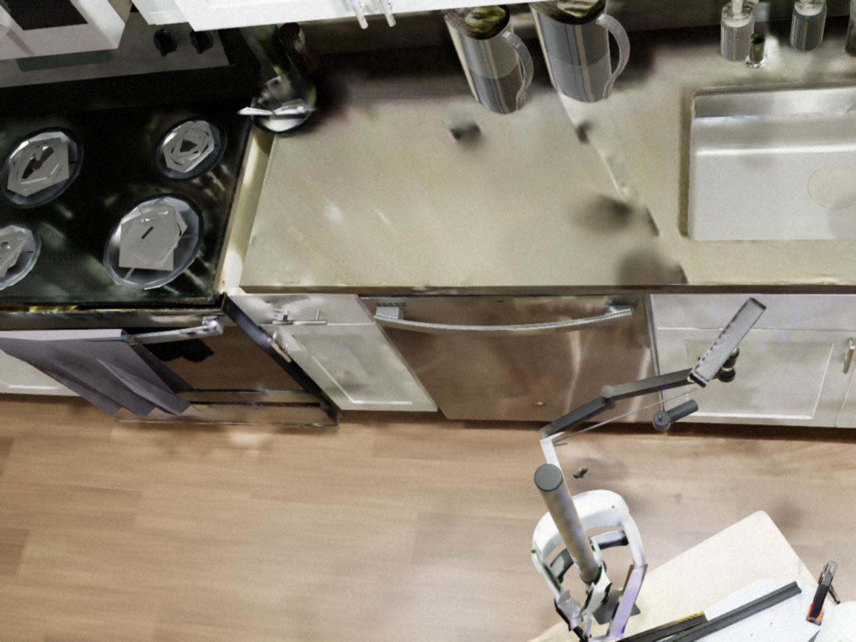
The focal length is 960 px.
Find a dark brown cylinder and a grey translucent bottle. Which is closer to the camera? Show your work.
Dark brown cylinder: pixel (305, 56), depth ~ 222.6 cm
Grey translucent bottle: pixel (804, 35), depth ~ 194.4 cm
Compare the depths: 194.4 < 222.6
Closer to the camera: grey translucent bottle
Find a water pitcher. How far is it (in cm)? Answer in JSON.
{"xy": [500, 87], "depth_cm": 202.7}
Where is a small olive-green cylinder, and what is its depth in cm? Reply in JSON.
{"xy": [755, 51], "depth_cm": 195.8}
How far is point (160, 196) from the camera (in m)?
2.27
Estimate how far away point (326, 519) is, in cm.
281.3
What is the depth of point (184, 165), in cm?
228.8
